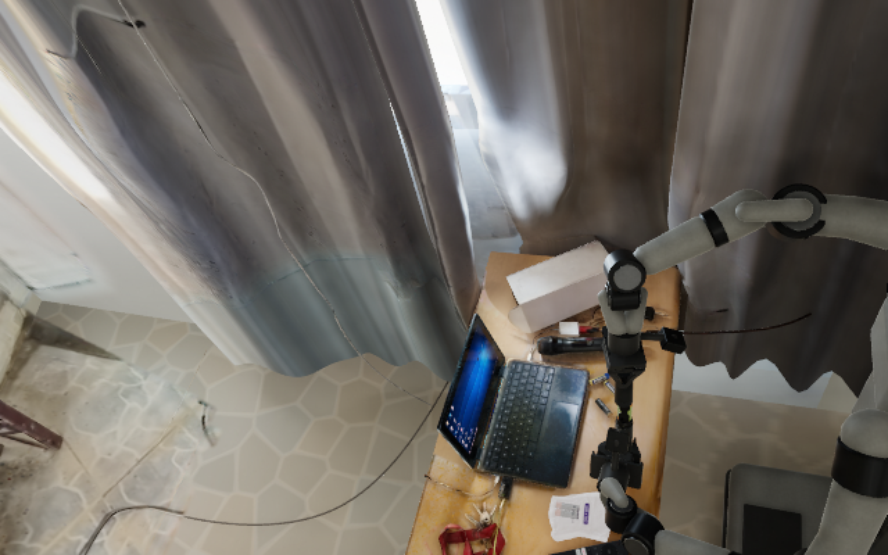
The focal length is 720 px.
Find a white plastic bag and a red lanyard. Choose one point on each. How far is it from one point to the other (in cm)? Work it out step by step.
White plastic bag: pixel (582, 518), depth ~ 153.4 cm
Red lanyard: pixel (468, 536), depth ~ 157.8 cm
Difference across the image ~ 24.7 cm
Depth difference = 157.8 - 153.4 = 4.4 cm
Straight-line distance = sqrt(difference across the image**2 + depth difference**2) = sqrt(24.7**2 + 4.4**2) = 25.1 cm
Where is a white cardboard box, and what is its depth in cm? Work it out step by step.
Location: (539, 301)
Opposite edges: (547, 259), (570, 316)
Apparent size = sqrt((570 - 547)**2 + (316 - 259)**2) = 61 px
Physical size ~ 15.8 cm
Distance from the camera = focal length * physical size / apparent size = 720 * 15.8 / 61 = 186.5 cm
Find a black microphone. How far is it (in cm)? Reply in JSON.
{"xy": [550, 348], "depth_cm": 176.5}
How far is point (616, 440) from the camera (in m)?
1.382
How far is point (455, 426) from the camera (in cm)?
157.8
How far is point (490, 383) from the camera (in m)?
1.733
